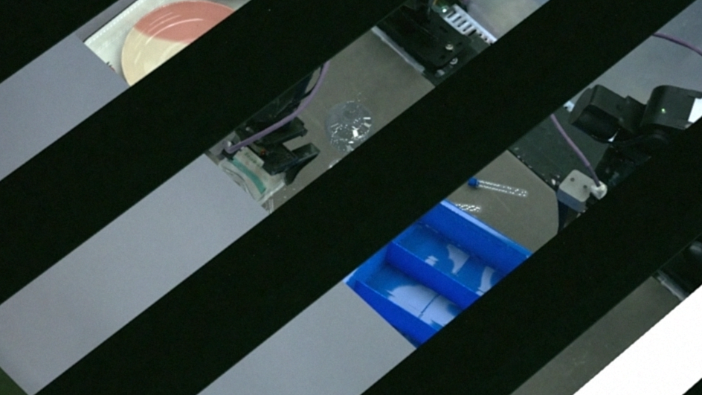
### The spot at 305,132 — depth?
401cm.

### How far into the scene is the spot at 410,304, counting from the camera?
411cm.

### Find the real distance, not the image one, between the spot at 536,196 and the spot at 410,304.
27cm.

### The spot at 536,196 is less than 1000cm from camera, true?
Yep.

